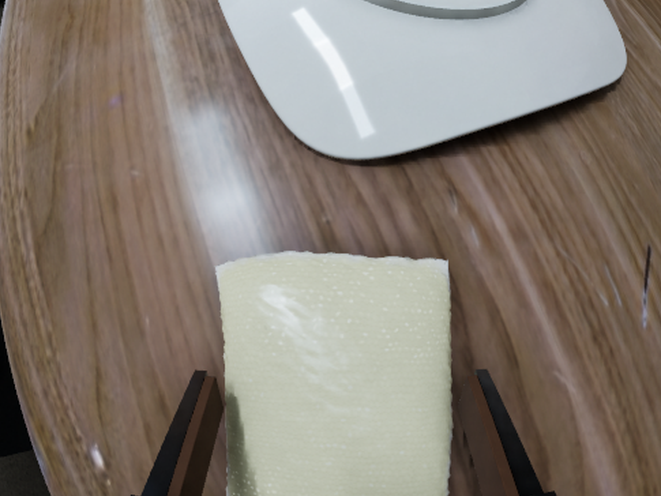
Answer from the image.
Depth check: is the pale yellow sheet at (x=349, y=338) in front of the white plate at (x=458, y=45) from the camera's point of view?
yes
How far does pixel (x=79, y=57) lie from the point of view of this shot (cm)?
18.0 cm
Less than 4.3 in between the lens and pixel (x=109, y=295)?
no
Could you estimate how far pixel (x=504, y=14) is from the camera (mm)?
155 mm
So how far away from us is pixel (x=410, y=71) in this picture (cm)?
15.3 cm
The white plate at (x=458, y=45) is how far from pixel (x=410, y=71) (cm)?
2.5 cm
